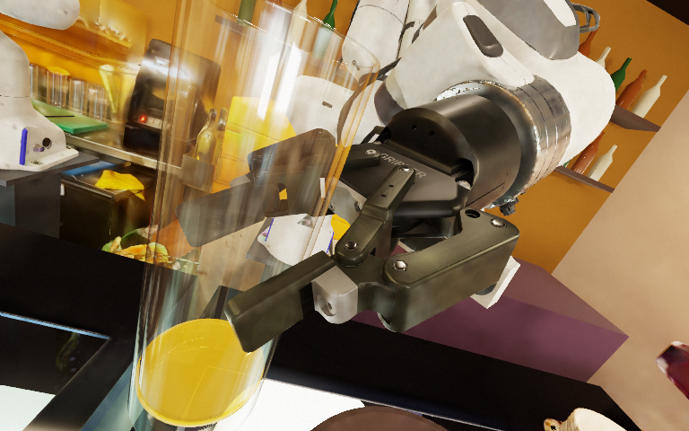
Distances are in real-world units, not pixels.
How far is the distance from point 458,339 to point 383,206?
167.7 cm

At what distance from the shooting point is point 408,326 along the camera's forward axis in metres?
0.103

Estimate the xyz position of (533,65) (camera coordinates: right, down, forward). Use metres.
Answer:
(0.134, -0.107, 0.204)

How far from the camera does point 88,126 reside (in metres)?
1.247

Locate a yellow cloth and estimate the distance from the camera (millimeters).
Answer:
(111,176), 1174 millimeters

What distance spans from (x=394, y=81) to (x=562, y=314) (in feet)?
5.747

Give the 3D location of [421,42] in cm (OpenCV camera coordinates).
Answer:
(5.3, -11.9, 19.7)

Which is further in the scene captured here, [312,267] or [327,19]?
[327,19]

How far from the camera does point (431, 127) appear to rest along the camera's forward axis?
150 mm

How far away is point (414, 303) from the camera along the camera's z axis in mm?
96

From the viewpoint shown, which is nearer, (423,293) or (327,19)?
(423,293)

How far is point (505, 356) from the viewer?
5.232 feet

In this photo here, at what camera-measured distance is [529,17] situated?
198mm

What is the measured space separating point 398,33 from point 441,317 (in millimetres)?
1330

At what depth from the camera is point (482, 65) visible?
0.172 metres

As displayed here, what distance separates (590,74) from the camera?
0.709ft

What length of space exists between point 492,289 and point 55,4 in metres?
0.800

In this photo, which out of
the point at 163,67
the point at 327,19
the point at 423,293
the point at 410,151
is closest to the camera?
the point at 423,293
